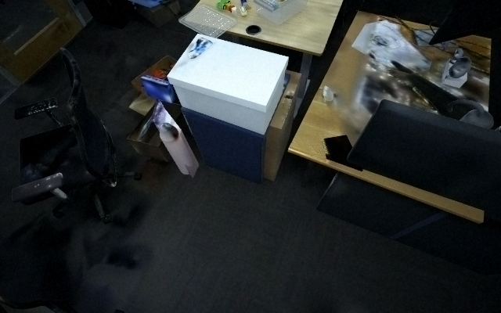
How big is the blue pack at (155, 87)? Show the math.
Physical size ≈ 18.8 cm
Endpoints: (143, 83), (173, 93)
Size in pixels = √((173 - 143)² + (93 - 83)²) = 32 px
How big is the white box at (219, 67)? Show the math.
Physical size ≈ 51.1 cm
Endpoints: (181, 56), (278, 85)
Size in pixels = √((278 - 181)² + (85 - 56)²) = 101 px
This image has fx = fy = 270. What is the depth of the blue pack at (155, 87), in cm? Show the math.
Distance = focal length · physical size / size in pixels = 270 · 18.8 / 32 = 158.6 cm
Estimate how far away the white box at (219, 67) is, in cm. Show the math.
Distance = focal length · physical size / size in pixels = 270 · 51.1 / 101 = 136.6 cm
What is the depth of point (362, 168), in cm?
126.7
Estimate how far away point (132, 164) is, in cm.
218.6
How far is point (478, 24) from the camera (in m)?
1.474
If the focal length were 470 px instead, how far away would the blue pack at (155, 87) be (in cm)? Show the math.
Distance = focal length · physical size / size in pixels = 470 · 18.8 / 32 = 276.1 cm
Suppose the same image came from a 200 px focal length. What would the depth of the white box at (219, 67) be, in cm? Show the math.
Distance = focal length · physical size / size in pixels = 200 · 51.1 / 101 = 101.2 cm
